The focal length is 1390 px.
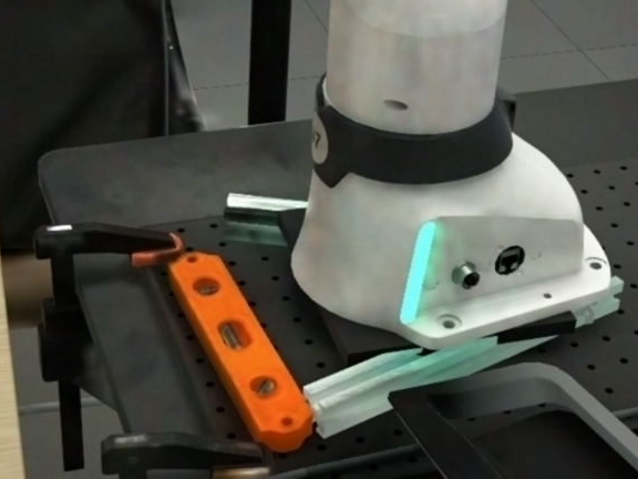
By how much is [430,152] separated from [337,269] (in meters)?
0.112

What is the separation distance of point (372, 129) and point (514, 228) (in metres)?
0.127

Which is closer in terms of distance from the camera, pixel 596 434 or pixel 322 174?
pixel 596 434

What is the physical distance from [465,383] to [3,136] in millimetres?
724

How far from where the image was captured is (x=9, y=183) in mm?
1387

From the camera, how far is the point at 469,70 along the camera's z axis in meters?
0.841

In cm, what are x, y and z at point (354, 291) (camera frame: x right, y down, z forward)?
(2.4, 3.4, 91.9)

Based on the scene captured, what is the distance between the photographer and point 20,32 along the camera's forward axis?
142.7 centimetres

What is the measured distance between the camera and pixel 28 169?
1394 millimetres

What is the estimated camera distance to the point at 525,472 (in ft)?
2.604

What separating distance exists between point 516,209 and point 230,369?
21.3cm

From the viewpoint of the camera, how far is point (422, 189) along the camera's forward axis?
2.877 ft

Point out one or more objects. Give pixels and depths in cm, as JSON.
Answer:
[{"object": "spirit level", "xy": [213, 303], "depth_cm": 95.3}]

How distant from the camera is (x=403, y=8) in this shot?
2.676 ft

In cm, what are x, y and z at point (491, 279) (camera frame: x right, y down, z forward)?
(11.5, 2.7, 93.2)

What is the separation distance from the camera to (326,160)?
0.896 m

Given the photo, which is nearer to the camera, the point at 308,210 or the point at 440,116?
the point at 440,116

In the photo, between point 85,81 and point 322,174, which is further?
point 85,81
